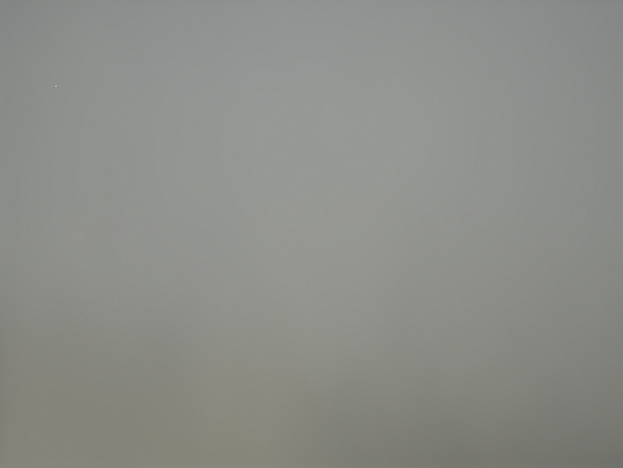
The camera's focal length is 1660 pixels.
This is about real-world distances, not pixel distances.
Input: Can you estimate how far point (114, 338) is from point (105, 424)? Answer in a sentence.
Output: That's roughly 0.30 m.
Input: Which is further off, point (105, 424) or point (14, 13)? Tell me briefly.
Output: point (105, 424)
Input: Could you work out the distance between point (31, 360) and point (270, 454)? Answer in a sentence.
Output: It comes to 0.66 m.
